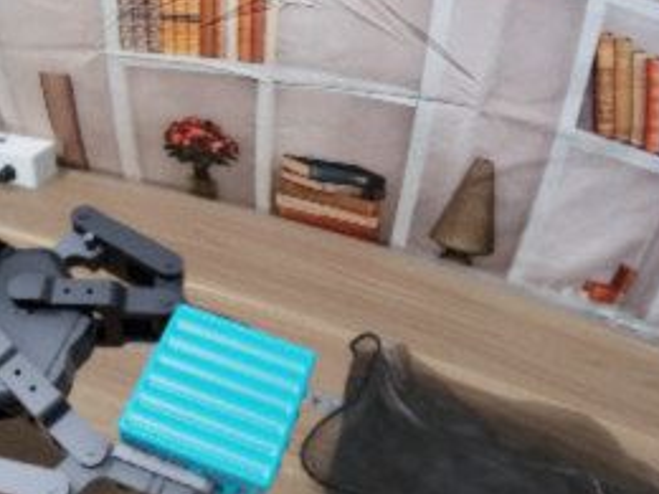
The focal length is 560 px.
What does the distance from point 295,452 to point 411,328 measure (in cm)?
20.6

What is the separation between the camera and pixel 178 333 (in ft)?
0.625

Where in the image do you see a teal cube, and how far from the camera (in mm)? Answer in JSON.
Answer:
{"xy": [247, 406], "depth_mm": 179}

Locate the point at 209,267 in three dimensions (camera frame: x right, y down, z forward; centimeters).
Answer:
(-13.0, 2.1, 59.9)

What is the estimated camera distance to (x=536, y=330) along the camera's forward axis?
0.615 meters

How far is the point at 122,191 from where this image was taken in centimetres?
71.0

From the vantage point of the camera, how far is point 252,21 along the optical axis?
1.864 feet

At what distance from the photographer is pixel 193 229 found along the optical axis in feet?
2.156

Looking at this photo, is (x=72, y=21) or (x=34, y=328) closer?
(x=34, y=328)

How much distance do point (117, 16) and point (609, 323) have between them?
69.4 centimetres

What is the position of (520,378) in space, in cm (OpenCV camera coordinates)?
(19.8, 12.5, 54.2)

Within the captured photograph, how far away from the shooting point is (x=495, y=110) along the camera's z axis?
57.1cm

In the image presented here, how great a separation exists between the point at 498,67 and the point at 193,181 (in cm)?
39.5

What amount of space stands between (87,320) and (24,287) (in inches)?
1.12

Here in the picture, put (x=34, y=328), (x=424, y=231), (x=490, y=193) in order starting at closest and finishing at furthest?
(x=34, y=328) → (x=490, y=193) → (x=424, y=231)

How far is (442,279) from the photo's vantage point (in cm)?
66.0

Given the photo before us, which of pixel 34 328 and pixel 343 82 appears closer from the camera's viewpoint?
pixel 34 328

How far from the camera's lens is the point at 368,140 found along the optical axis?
24.33 inches
